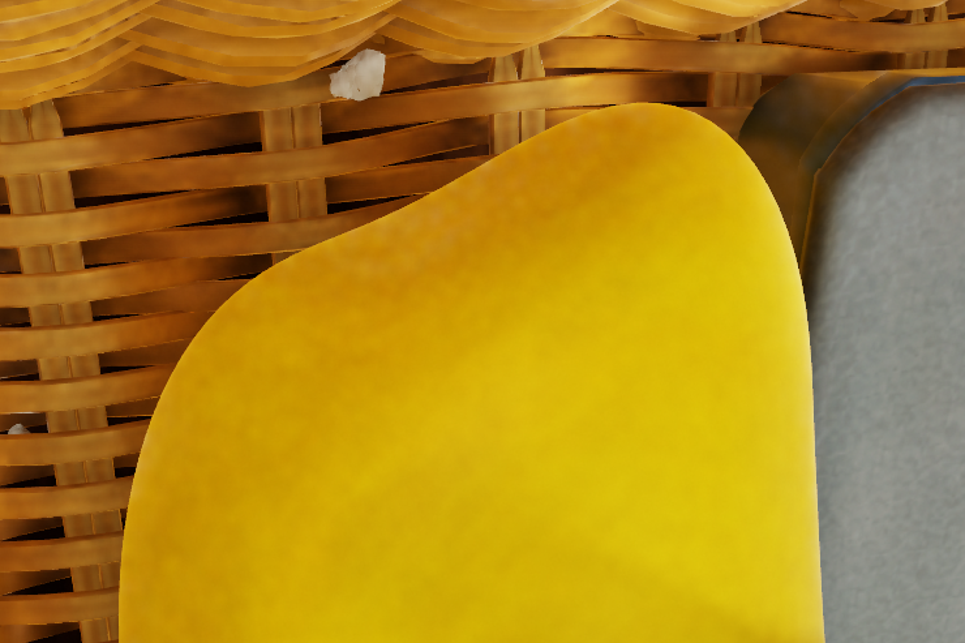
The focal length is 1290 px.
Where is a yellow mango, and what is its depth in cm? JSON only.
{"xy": [540, 524], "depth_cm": 8.4}
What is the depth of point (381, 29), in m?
0.114
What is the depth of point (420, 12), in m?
0.109
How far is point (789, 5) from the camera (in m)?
0.120
